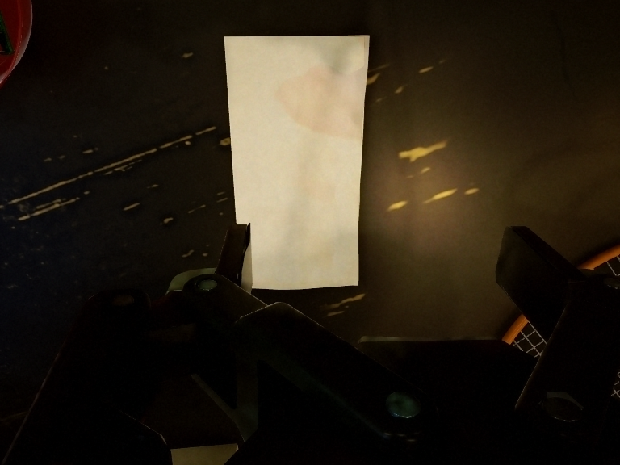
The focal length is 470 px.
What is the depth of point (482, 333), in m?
0.361
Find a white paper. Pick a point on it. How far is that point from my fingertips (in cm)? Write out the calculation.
Where the fingertips would meet: at (371, 234), depth: about 17.1 cm
White paper: at (281, 91), depth: about 28.2 cm
Forward = object depth - fingertip depth = 28.2 - 17.1 = 11.1 cm
Right of the fingertips: about -4.0 cm
Down from the fingertips: about -8.6 cm
Total distance = sqrt(forward^2 + right^2 + down^2) = sqrt(11.1^2 + (-4.0)^2 + (-8.6)^2) = 14.6 cm
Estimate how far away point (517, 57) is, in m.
0.282
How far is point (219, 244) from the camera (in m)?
0.323
